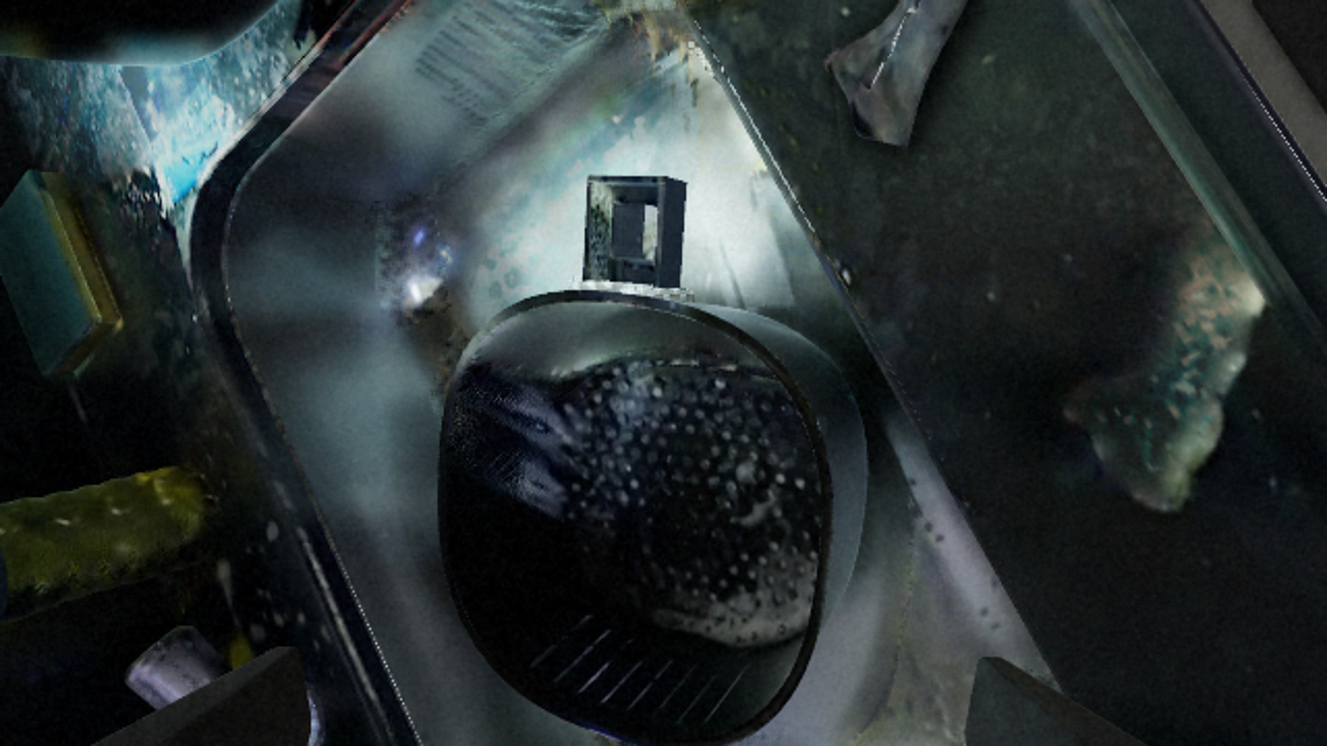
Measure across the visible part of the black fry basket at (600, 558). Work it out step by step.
Real size ≈ 22.0 cm
Edges: (437, 492), (858, 550)
Size in the image = sqrt((858 - 437)^2 + (550 - 492)^2) = 425 px
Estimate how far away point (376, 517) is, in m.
0.481
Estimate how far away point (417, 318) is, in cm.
56.8
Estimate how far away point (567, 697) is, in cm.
43.3
